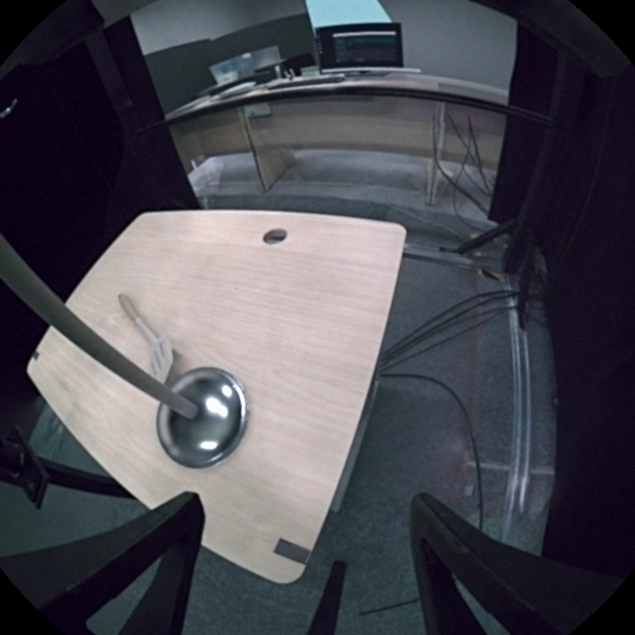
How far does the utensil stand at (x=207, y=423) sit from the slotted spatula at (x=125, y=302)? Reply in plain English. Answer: About 33.7 centimeters.
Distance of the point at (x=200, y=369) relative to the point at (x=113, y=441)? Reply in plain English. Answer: Approximately 19.7 centimeters.
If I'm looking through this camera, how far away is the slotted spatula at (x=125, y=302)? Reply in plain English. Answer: Roughly 47.2 centimeters from the viewpoint.
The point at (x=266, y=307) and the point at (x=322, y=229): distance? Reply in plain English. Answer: Around 20.7 centimeters, point to point.
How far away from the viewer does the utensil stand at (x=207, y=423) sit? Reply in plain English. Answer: Around 31.7 centimeters.
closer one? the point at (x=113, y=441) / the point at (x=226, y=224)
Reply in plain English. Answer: It's the point at (x=113, y=441).
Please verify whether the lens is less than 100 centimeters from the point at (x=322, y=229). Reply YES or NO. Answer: YES.
